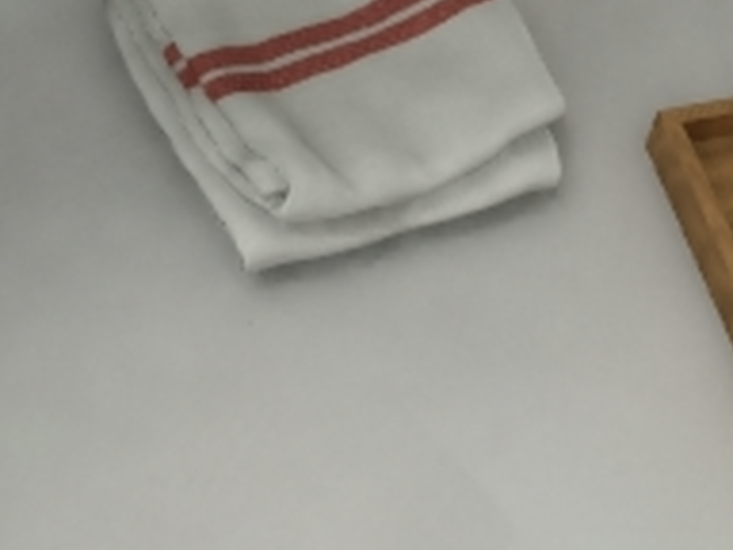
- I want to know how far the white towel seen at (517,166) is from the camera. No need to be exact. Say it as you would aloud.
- fifty-eight centimetres
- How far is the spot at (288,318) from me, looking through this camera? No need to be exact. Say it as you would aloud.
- fifty-six centimetres
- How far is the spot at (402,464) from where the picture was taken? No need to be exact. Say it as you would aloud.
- fifty-three centimetres
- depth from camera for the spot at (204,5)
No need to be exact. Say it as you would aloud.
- fifty-nine centimetres
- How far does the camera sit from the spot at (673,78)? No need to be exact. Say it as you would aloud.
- sixty-three centimetres
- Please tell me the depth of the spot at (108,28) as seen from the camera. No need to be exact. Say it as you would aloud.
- sixty-three centimetres
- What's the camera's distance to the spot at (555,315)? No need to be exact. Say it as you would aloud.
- fifty-seven centimetres
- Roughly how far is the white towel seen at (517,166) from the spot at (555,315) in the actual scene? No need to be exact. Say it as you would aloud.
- six centimetres
